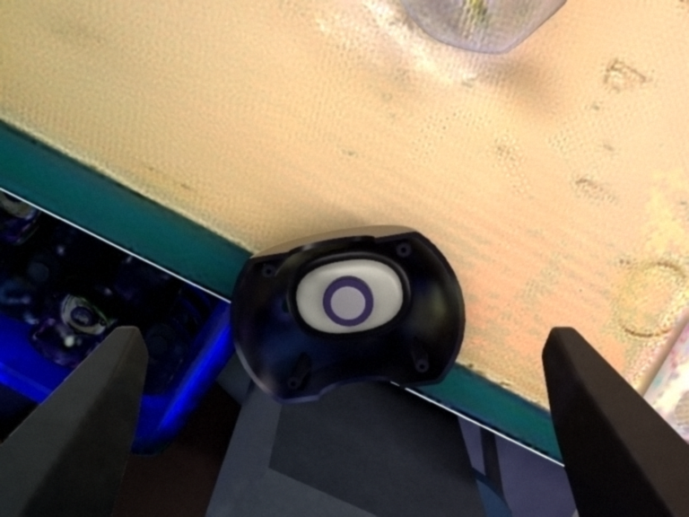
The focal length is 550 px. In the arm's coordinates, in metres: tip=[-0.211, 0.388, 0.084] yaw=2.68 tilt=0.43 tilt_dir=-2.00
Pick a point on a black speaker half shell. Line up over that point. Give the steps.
Black speaker half shell: pixel (358, 283)
Where the gripper would land: (349, 208)
Gap right in the image ≈ 0.003 m
Gap up in the image ≈ -0.025 m
Image right, in the arm's axes = (cos(yaw), sin(yaw)) = (cos(2.68), sin(2.68)) = (-0.895, 0.445)
Image up, in the arm's axes = (-sin(yaw), cos(yaw)) = (-0.445, -0.895)
Move = gap right × image right + gap up × image up = 0.003 × (-0.895, 0.445) + (-0.025) × (-0.445, -0.895) = (0.008, 0.024) m
Target = tip + move = (-0.211, 0.388) + (0.008, 0.024) = (-0.203, 0.412) m
Distance to move = √(0.008² + 0.024²) = 0.025 m
Lined up already (within 0.02 m)? 0.025 ≥ 0.02, so no
